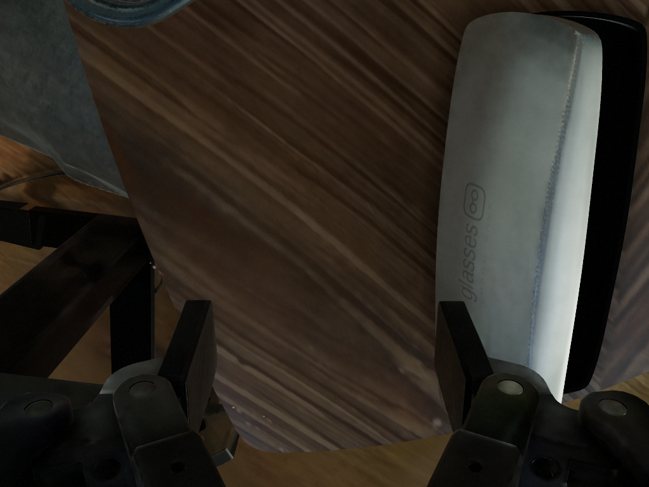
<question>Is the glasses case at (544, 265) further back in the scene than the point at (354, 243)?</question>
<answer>Nope.</answer>
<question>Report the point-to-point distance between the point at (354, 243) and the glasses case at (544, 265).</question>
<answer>99 millimeters.</answer>
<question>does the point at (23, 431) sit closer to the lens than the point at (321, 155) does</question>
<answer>Yep.</answer>
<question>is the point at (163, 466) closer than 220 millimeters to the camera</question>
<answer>Yep.</answer>
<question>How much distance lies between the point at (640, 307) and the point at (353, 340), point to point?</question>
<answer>127 millimeters.</answer>
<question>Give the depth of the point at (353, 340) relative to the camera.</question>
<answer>297 millimeters.</answer>
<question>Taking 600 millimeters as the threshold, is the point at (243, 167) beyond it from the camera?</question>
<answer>Nope.</answer>
